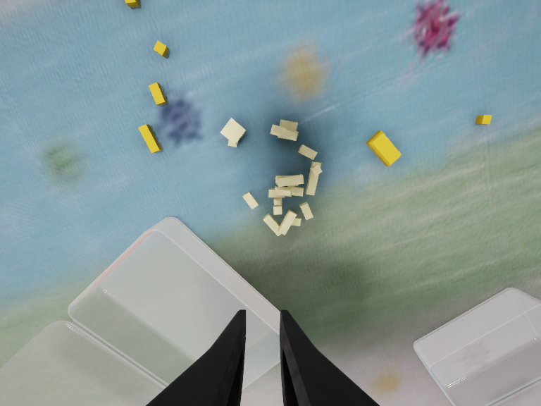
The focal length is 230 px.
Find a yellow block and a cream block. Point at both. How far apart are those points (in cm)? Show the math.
Yellow block: pixel (379, 148), depth ~ 11.1 cm
Cream block: pixel (284, 180), depth ~ 10.9 cm
Difference across the image ~ 4.8 cm
Depth difference = 11.1 - 10.9 = 0.2 cm
Total distance = sqrt(difference across the image**2 + depth difference**2) = sqrt(4.8**2 + 0.2**2) = 4.8 cm
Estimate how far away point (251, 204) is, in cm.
11.6
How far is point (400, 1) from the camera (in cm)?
9.9
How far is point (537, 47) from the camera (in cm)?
10.6
